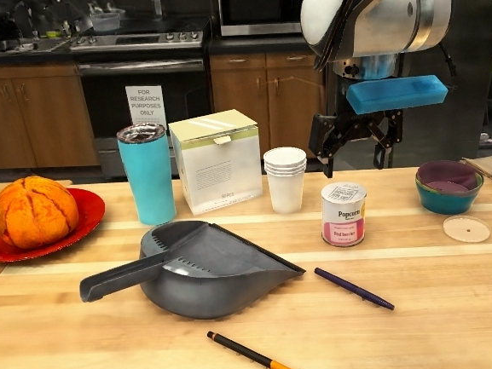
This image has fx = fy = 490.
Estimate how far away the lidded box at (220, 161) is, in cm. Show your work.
Real size ≈ 18.5 cm
Edge pixels: (210, 114), (230, 204)
Size in pixels = √((230 − 210)² + (204 − 114)²) = 92 px
Depth = focal length × real size / size in pixels = 490 × 18.5 / 92 = 98.5 cm
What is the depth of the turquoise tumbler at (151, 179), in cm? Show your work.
Real size ≈ 7.6 cm
Edge pixels: (129, 183), (171, 177)
Size in pixels = √((171 − 129)² + (183 − 177)²) = 42 px
Depth = focal length × real size / size in pixels = 490 × 7.6 / 42 = 88.7 cm
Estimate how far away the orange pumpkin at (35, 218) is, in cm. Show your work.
Real size ≈ 12.4 cm
Edge pixels: (24, 178), (43, 244)
Size in pixels = √((43 − 24)² + (244 − 178)²) = 69 px
Depth = focal length × real size / size in pixels = 490 × 12.4 / 69 = 88.1 cm
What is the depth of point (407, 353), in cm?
63.6
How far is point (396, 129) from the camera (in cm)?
77.8
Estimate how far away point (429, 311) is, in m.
0.699
